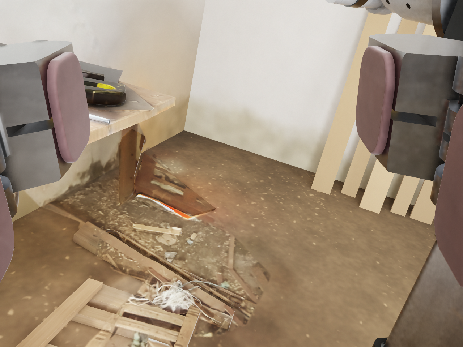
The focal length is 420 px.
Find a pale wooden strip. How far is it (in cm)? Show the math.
Location: (174, 231)
Edges: (133, 225), (181, 232)
Size in pixels = sqrt((181 - 133)**2 + (232 - 225)**2) = 49 px
Actual size ~ 23.1 cm
Depth = focal length * actual size / size in pixels = 420 * 23.1 / 49 = 198.0 cm
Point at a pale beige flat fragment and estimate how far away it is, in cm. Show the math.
Location: (162, 239)
Edges: (154, 238), (176, 241)
Size in pixels = sqrt((176 - 154)**2 + (241 - 238)**2) = 22 px
Actual size ~ 10.0 cm
Depth = focal length * actual size / size in pixels = 420 * 10.0 / 22 = 190.9 cm
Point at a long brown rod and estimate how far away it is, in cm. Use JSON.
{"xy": [127, 238], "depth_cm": 188.9}
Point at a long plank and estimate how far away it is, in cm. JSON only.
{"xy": [96, 243], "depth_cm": 177.7}
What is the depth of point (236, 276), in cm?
182.7
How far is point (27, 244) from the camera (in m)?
1.737
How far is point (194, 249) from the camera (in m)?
1.941
